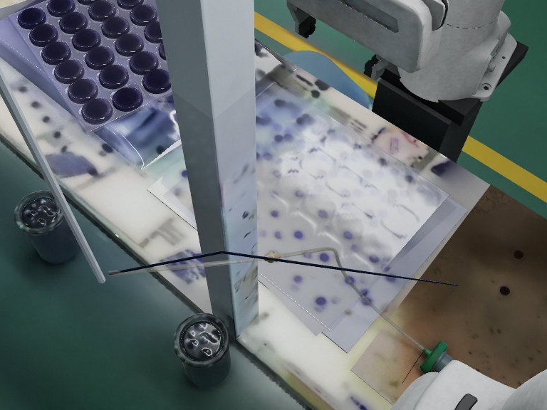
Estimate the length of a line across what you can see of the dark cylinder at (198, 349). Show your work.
Real span ~ 6.3 cm
Edges: (174, 349), (229, 349)
Span in the image = 229 - 174 = 55 px
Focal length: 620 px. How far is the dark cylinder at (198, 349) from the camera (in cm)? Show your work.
Depth = focal length * real span / span in the image = 620 * 6.3 / 55 = 71.0 cm
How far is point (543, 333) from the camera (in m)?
0.806
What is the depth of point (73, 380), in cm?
79.2
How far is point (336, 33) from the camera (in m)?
2.204
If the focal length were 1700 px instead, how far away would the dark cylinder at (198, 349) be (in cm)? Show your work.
Depth = focal length * real span / span in the image = 1700 * 6.3 / 55 = 194.7 cm
